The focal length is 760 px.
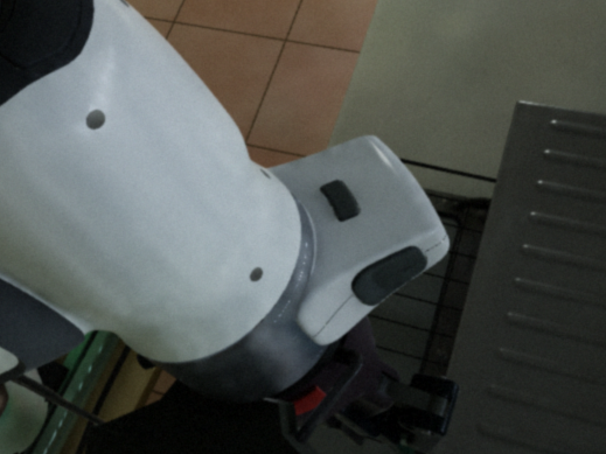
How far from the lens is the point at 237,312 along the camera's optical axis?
263mm

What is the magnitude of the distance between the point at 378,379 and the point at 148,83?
207 millimetres

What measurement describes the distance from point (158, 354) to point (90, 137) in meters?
0.104

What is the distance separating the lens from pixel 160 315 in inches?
9.96

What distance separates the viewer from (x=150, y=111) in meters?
0.210

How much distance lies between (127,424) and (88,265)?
0.130 metres

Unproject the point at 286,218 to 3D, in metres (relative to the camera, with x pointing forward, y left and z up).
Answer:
(0.278, 0.006, 0.003)

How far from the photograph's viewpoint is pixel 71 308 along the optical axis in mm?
247

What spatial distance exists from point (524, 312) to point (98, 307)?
404 millimetres

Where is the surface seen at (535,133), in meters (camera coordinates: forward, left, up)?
(0.637, -0.188, 0.075)

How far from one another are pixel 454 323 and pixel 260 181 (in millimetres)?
527

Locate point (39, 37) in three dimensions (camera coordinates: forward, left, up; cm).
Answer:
(19.3, 6.6, 4.7)

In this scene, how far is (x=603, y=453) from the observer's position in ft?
1.703

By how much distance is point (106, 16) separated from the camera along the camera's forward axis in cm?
20.5

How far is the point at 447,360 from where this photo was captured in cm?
74.5

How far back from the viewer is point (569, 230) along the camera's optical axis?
1.953ft

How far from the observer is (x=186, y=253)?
232 mm
